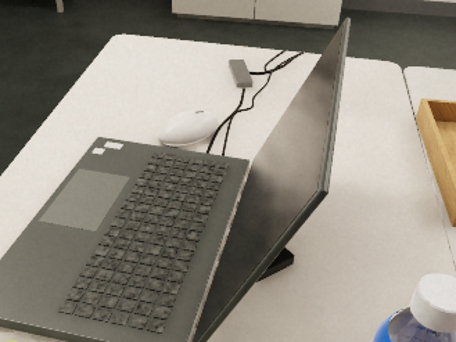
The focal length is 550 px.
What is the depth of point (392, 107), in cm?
95.8
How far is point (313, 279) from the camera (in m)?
0.624
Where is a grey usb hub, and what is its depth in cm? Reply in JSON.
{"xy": [239, 69], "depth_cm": 103.1}
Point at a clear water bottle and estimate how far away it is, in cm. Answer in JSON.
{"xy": [416, 338], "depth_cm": 33.6}
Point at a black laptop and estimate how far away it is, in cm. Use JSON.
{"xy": [153, 244], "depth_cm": 64.0}
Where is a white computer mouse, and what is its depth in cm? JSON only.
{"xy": [172, 129], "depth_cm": 82.4}
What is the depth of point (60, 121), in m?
0.886
